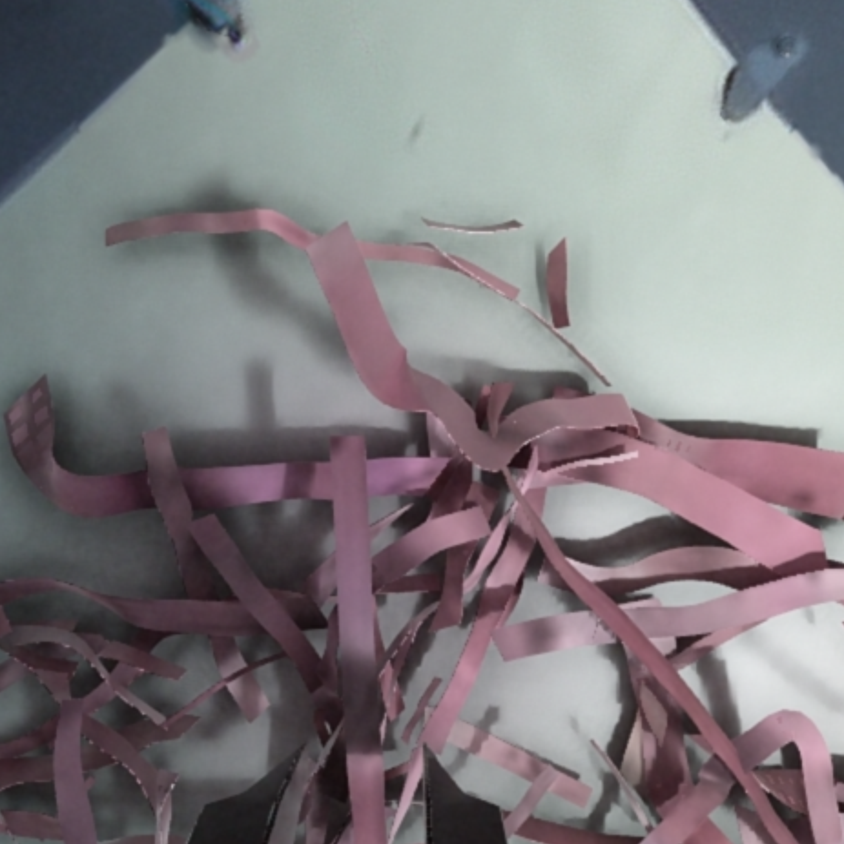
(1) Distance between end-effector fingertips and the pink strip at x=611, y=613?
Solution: Approximately 5.9 centimeters.
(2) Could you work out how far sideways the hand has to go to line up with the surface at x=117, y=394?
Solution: Left: 6.5 centimeters.
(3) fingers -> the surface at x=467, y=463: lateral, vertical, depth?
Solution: Right: 2.3 centimeters, then up: 5.3 centimeters, then forward: 4.1 centimeters.
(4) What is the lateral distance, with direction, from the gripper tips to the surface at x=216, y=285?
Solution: Left: 4.0 centimeters.
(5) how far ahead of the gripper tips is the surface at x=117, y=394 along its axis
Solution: Approximately 4.8 centimeters.
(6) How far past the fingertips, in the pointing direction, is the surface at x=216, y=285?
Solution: Approximately 4.8 centimeters.
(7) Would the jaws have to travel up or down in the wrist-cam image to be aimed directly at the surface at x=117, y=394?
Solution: Up.
